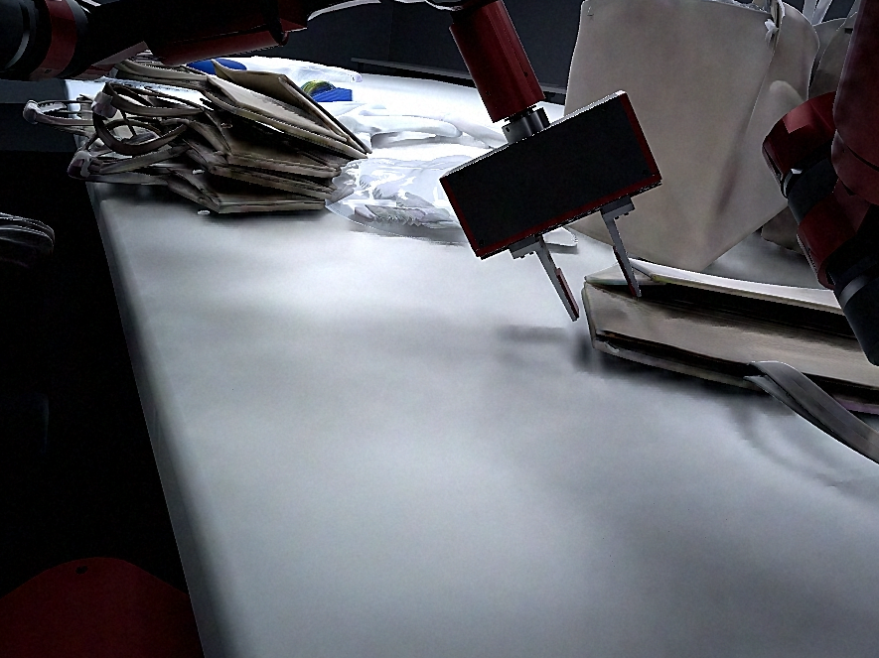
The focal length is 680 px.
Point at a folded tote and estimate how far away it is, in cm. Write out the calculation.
Pixel: (268, 146)
Opposite edges: (92, 114), (339, 152)
Span in pixels = √((339 - 92)² + (152 - 114)²) = 250 px
Physical span ≈ 30.8 cm
Depth = focal length · physical span / span in pixels = 680 · 30.8 / 250 = 83.8 cm
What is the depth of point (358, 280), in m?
0.659
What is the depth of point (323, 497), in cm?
34.3
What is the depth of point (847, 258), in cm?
34.8
